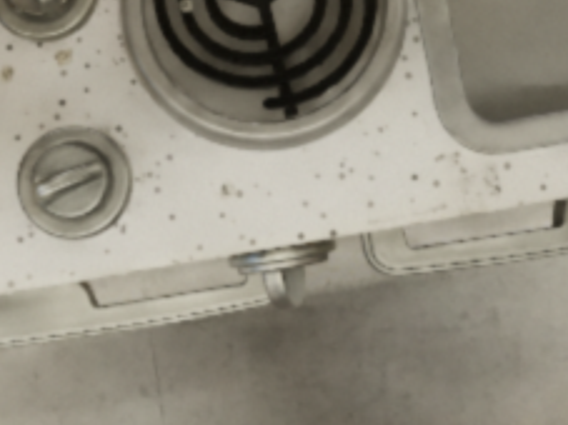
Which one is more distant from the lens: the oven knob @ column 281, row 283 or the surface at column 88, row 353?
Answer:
The surface at column 88, row 353, it's more distant.
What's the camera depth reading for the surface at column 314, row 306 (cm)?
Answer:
Maybe 96.7 cm.
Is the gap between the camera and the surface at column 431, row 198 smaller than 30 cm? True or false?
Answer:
false
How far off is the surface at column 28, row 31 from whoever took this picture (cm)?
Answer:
Around 39.4 cm.
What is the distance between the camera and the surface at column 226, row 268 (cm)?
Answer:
That's 96.4 cm.
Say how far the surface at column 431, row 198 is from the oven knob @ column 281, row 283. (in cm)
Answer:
Somewhere around 8.6 cm.
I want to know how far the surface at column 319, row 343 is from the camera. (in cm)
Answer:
It's about 96.5 cm away.
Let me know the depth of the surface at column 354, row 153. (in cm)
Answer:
Its depth is about 40.4 cm.
